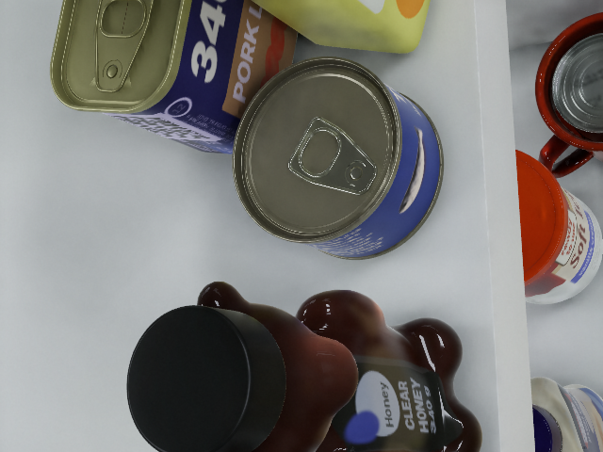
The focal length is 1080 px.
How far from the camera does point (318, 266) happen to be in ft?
1.365

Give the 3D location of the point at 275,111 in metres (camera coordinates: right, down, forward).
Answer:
(-0.009, -0.042, 0.395)

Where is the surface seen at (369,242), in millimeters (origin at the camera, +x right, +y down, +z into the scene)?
(25, 6, 387)

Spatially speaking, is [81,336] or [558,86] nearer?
[81,336]

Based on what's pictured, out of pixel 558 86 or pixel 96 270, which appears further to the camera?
pixel 558 86

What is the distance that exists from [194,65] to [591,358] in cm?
44.5

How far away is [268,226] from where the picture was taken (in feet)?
1.266

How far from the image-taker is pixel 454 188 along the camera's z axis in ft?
1.292

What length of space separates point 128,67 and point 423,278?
130 mm

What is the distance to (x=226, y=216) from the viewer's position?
442 millimetres

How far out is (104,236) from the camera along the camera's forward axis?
472 mm

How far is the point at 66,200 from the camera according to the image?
487mm

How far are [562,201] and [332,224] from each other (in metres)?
0.305

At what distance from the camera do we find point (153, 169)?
465 mm

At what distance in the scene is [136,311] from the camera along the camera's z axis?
17.95 inches

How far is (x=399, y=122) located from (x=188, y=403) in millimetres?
140

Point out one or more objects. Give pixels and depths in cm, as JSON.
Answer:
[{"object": "flat blue can", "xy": [319, 180], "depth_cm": 37.9}]

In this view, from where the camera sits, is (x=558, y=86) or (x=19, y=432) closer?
(x=19, y=432)
